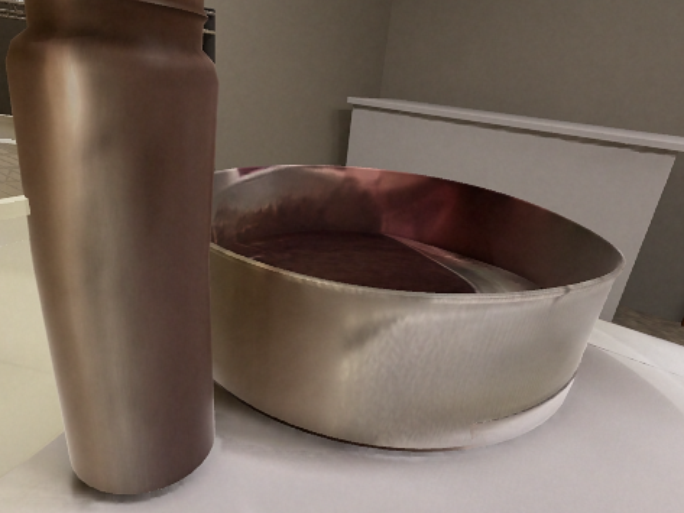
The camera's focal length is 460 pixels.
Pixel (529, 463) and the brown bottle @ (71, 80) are 10.0 inches apart.
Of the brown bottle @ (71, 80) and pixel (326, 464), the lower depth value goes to the brown bottle @ (71, 80).
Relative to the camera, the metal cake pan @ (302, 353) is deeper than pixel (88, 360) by 2.1 inches.
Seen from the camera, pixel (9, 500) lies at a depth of 7.0 inches.
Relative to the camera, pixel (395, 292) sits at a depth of 7.4 inches.
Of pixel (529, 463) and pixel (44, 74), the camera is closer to pixel (44, 74).
